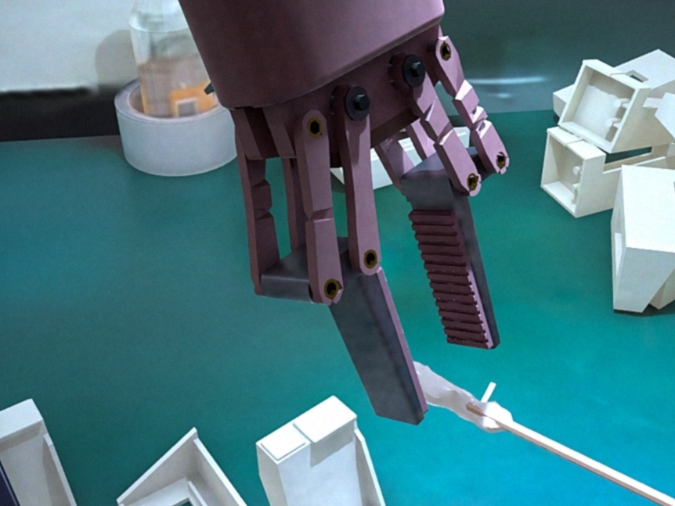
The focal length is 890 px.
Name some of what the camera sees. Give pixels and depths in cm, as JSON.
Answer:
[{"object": "white plastic bracket", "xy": [592, 101], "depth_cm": 64.1}, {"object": "wooden stick", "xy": [486, 412], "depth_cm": 35.1}]

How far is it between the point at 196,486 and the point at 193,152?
0.315 metres

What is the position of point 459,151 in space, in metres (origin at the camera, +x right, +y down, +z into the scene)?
(0.041, -0.034, 0.299)

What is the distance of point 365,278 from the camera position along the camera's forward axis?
0.277 meters

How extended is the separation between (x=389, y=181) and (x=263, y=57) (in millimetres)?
448

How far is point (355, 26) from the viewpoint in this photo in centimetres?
25.5

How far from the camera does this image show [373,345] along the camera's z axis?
0.290 metres

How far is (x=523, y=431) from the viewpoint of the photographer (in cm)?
34.2

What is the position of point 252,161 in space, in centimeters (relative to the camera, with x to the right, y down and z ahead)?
(-2.6, -2.8, 27.3)

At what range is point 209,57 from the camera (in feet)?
0.822

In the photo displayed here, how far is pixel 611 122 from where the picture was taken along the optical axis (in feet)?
2.030

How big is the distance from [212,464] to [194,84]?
0.349 metres

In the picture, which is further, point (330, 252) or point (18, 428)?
point (18, 428)

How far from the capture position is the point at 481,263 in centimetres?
31.9

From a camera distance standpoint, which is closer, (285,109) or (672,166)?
(285,109)

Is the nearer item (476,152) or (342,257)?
(342,257)

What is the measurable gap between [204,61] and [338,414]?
214mm

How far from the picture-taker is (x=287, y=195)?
0.286 metres
